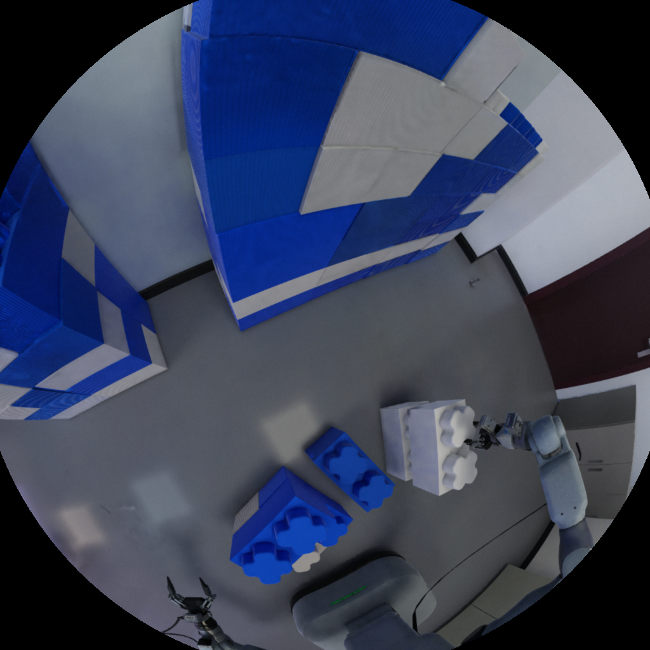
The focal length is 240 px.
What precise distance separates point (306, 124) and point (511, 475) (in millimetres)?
1997

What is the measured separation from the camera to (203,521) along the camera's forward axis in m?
0.630

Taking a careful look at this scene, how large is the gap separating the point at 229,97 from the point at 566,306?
2242 mm

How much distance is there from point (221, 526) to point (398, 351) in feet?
3.547

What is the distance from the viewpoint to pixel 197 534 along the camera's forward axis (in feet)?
1.971

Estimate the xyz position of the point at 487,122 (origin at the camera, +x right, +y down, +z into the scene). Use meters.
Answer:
(0.332, -0.415, 0.283)

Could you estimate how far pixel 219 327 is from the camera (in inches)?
34.76

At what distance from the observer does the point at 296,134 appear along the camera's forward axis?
0.229m

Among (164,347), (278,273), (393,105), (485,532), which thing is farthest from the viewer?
(485,532)

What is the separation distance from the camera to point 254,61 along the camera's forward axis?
0.367 feet

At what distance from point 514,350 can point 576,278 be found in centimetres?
78.4

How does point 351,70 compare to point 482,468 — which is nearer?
point 351,70

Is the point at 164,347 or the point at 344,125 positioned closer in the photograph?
the point at 344,125

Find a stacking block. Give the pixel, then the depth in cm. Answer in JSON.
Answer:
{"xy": [430, 439], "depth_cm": 64.9}

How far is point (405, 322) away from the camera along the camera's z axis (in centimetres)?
112.3

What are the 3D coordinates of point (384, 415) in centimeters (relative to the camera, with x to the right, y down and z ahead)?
(24.6, 37.4, 92.6)

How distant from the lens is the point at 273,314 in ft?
3.040

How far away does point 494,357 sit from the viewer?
4.106 ft
